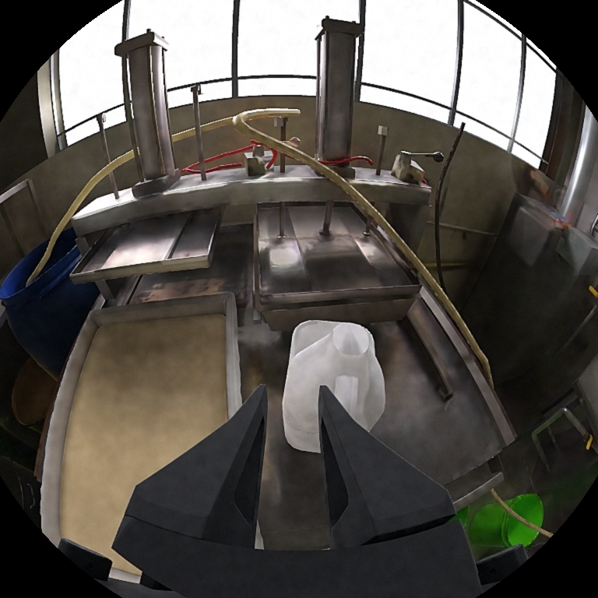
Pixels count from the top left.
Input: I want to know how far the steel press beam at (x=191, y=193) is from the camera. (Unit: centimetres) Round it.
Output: Estimated at 44 centimetres.
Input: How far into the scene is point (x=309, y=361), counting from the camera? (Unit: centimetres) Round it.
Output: It's 23 centimetres away.
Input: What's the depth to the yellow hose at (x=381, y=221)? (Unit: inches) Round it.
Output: About 18 inches from the camera.
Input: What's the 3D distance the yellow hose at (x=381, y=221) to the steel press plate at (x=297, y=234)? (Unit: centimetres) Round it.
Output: 24 centimetres or so.
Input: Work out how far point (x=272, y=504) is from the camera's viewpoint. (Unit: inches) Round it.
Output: 11 inches from the camera.
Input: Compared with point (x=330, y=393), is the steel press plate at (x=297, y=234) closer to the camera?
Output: no
